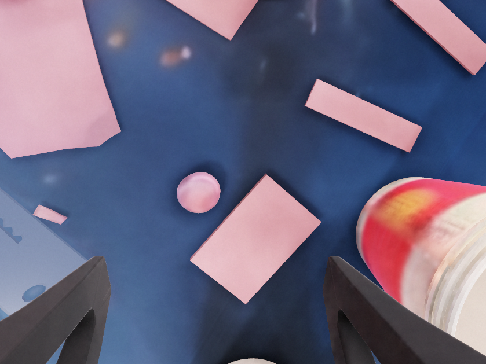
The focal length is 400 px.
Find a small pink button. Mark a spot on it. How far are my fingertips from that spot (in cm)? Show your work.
Where the fingertips would meet: at (216, 272), depth ~ 11.6 cm
Small pink button: at (200, 192), depth ~ 17.4 cm
Forward = object depth - fingertip depth = 17.4 - 11.6 = 5.8 cm
Right of the fingertips ~ -0.7 cm
Down from the fingertips ~ -2.3 cm
Straight-line distance = sqrt(forward**2 + right**2 + down**2) = sqrt(5.8**2 + (-0.7)**2 + (-2.3)**2) = 6.3 cm
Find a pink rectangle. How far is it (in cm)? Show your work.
Location: (239, 236)
Edge pixels: (218, 282), (293, 197)
Size in the image = sqrt((293 - 218)**2 + (282 - 197)**2) = 113 px
True size ~ 5.3 cm
Depth = focal length * true size / size in the image = 400 * 5.3 / 113 = 18.8 cm
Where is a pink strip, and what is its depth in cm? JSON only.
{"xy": [441, 17], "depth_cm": 17.1}
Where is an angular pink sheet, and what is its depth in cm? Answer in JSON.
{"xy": [61, 94], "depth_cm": 16.8}
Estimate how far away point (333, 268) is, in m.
0.106
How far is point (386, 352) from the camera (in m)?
0.075
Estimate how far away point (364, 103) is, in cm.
17.6
